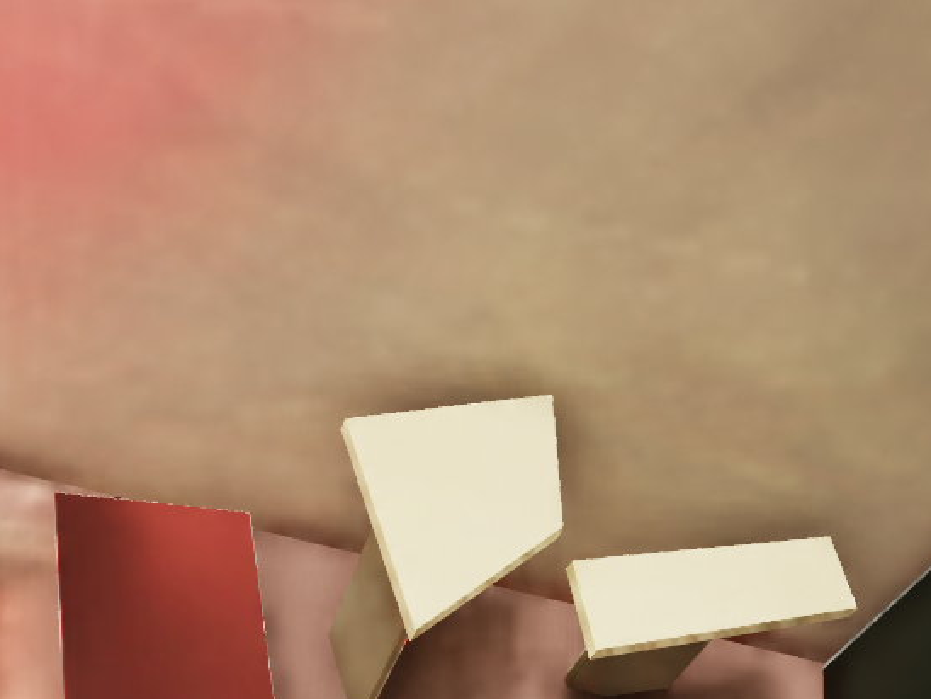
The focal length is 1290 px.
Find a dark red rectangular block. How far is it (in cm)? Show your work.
Pixel: (192, 613)
Endpoints: (61, 649), (266, 639)
Apparent span = sqrt((266 - 61)**2 + (649 - 639)**2) = 205 px
Physical span ~ 2.2 cm
Depth = focal length * physical span / apparent span = 1290 * 2.2 / 205 = 13.8 cm
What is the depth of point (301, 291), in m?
0.143
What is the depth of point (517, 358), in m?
0.147
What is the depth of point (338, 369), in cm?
15.2
